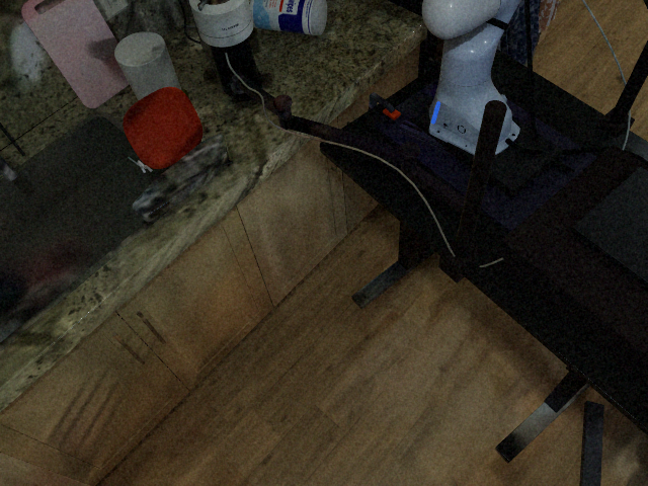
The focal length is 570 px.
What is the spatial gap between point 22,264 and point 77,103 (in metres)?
0.481

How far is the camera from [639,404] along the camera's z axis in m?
1.068

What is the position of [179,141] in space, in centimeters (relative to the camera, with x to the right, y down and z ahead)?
(-37.2, -26.3, 148.0)

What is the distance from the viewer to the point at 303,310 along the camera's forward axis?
2.186 meters

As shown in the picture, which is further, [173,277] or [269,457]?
[269,457]

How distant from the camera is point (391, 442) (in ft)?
6.257

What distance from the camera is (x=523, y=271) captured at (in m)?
1.181

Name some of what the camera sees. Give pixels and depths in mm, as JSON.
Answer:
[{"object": "grey cylinder", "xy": [133, 54], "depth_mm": 1464}, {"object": "glossy grey block", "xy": [203, 156], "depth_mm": 1458}]

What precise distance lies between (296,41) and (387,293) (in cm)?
98.5

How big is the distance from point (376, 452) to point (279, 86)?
120.3cm

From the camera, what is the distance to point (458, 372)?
2.013 m

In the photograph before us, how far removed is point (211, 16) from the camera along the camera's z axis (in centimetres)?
134.1

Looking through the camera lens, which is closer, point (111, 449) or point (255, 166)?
point (255, 166)

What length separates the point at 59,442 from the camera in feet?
5.038

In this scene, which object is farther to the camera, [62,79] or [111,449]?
[111,449]

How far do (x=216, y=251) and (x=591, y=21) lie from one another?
2.382m

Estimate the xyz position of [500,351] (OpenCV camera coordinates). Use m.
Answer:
(0.628, 0.387, 2.038)

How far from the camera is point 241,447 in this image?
1.940 meters
